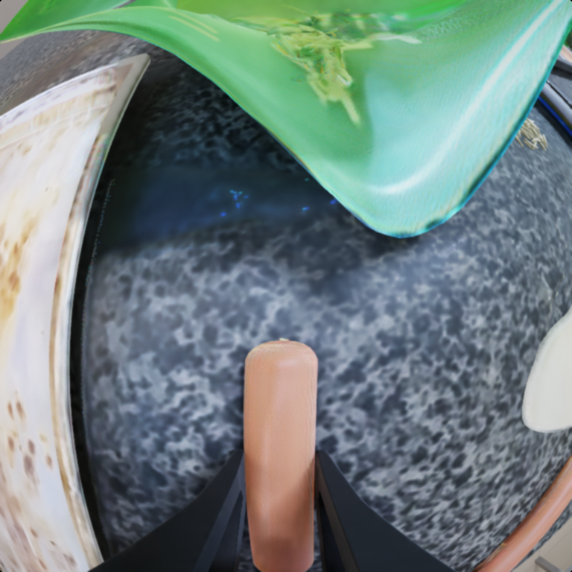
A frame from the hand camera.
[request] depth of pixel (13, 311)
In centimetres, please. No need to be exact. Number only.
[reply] 10
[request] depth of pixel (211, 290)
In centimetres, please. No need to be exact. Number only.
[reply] 10
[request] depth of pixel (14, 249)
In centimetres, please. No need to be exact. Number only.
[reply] 10
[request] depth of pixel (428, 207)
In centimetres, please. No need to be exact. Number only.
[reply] 6
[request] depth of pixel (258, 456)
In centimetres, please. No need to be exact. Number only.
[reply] 8
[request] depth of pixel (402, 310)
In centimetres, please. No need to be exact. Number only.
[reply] 10
